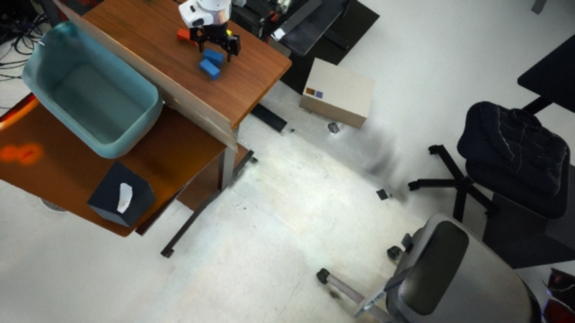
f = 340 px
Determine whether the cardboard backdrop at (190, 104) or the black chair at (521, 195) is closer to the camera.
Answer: the cardboard backdrop
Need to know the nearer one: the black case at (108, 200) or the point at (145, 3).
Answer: the black case at (108, 200)
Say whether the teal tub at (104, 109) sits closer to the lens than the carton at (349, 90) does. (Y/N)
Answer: Y
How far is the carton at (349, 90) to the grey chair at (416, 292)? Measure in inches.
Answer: approximately 51.8in
